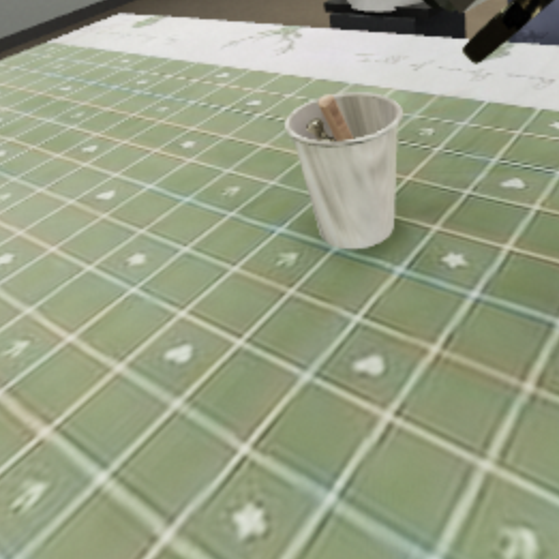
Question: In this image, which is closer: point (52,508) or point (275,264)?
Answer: point (52,508)

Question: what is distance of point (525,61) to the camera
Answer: 0.615 m

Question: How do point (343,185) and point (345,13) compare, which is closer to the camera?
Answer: point (343,185)

